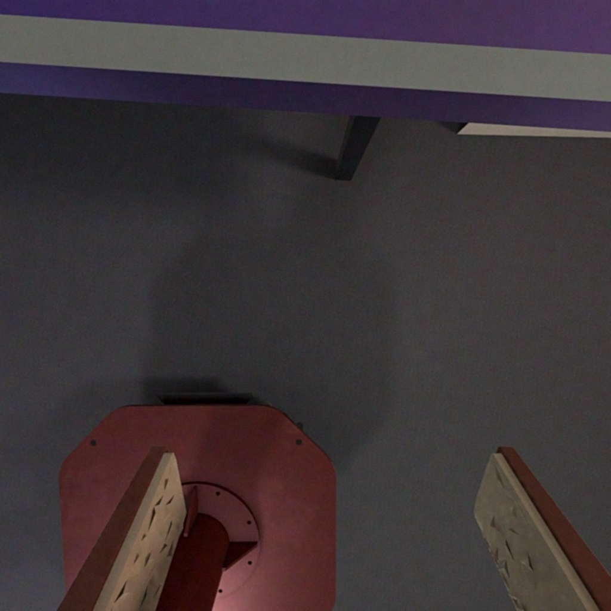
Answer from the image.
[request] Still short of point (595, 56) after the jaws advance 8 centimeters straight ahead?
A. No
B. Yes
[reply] B. Yes
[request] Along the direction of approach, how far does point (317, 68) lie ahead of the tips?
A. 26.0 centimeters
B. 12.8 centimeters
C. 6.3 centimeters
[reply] B. 12.8 centimeters
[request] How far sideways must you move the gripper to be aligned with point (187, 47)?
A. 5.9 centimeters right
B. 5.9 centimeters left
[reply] B. 5.9 centimeters left
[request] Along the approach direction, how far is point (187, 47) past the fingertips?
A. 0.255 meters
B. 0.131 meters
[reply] B. 0.131 meters
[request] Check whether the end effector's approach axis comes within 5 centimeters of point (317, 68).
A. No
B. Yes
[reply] A. No
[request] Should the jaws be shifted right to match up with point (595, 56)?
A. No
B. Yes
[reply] B. Yes
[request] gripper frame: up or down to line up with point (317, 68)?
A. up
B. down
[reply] A. up
